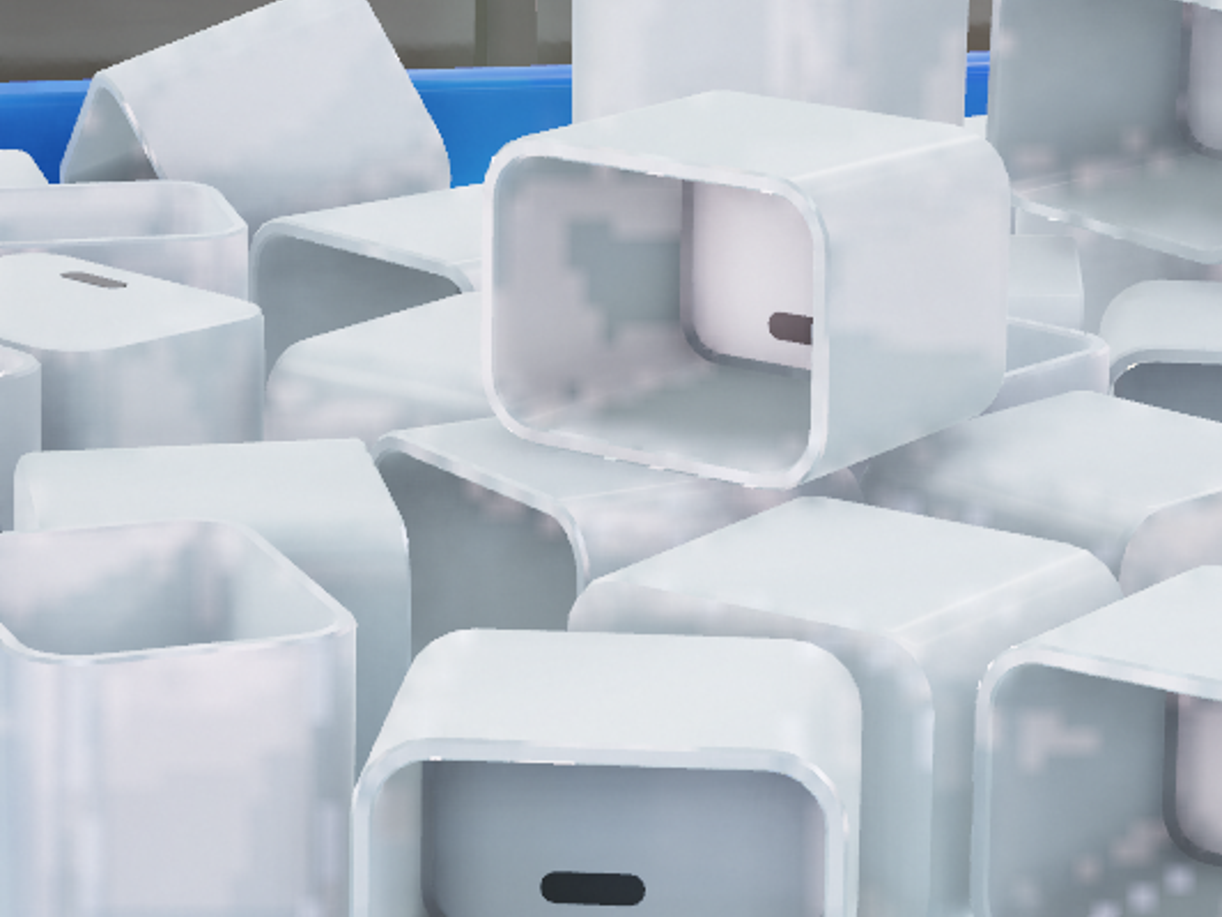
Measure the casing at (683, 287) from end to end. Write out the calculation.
Actual size ≈ 4.9 cm
Endpoints: (482, 282), (1007, 297)
Size in pixels = √((1007 - 482)² + (297 - 282)²) = 525 px
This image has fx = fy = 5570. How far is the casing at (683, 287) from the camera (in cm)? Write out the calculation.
Distance = focal length × actual size / size in pixels = 5570 × 4.9 / 525 = 52.0 cm
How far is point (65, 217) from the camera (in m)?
0.609
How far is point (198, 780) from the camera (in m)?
0.445
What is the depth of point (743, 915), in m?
0.464
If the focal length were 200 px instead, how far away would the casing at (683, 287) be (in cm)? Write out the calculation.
Distance = focal length × actual size / size in pixels = 200 × 4.9 / 525 = 1.9 cm
